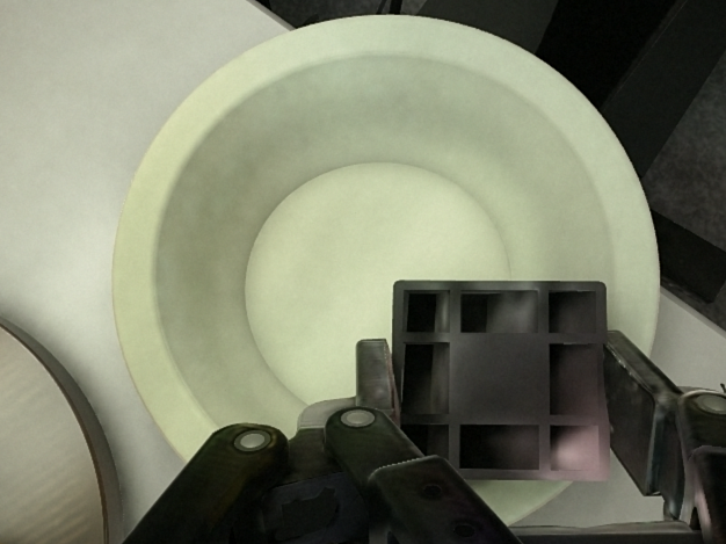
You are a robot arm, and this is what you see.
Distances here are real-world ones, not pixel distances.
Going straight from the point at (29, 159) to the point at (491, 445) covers 7.4 inches.
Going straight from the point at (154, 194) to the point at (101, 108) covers 2.7 inches.
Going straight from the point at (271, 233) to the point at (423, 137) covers 2.4 inches.
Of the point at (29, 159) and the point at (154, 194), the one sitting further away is the point at (29, 159).
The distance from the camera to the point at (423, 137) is 9.2 inches.
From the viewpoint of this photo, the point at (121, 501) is 8.5 inches away.
